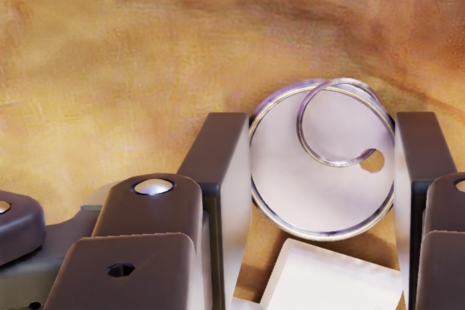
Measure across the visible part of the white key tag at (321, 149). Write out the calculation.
Real size ~ 3.1 cm
Edges: (321, 78), (321, 241)
Size in the image = 241 - 78 = 163 px
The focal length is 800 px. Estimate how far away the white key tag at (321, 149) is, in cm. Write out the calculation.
Depth = focal length * real size / size in the image = 800 * 3.1 / 163 = 15.2 cm
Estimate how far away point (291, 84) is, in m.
0.14
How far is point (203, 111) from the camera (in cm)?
16.2
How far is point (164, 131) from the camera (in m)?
0.16
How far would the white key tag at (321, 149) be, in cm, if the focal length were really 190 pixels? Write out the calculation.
Depth = focal length * real size / size in the image = 190 * 3.1 / 163 = 3.6 cm
